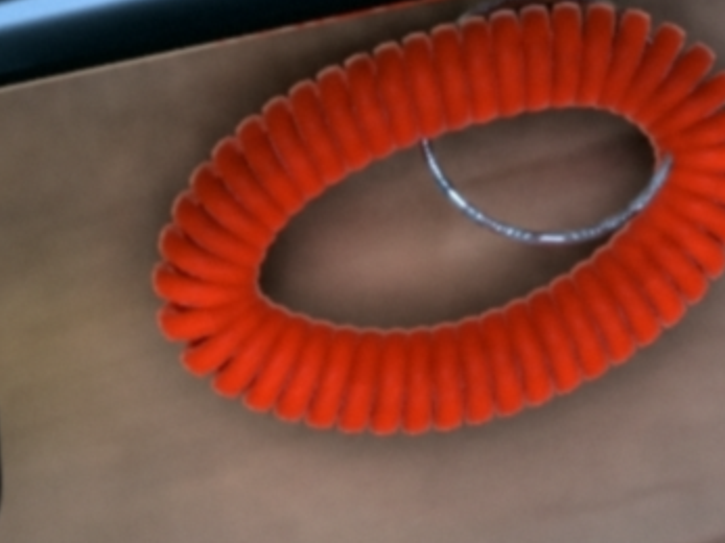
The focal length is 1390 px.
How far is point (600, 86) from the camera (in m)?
0.135
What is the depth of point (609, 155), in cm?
14.5
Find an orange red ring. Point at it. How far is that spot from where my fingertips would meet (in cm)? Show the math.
Where the fingertips would meet: at (468, 460), depth: about 11.2 cm
Orange red ring: at (251, 347), depth: about 13.5 cm
Ahead = object depth - fingertip depth = 13.5 - 11.2 = 2.3 cm
Right of the fingertips: about -2.0 cm
Down from the fingertips: about -0.5 cm
Straight-line distance = sqrt(ahead^2 + right^2 + down^2) = sqrt(2.3^2 + (-2.0)^2 + (-0.5)^2) = 3.1 cm
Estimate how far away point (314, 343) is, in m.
0.136
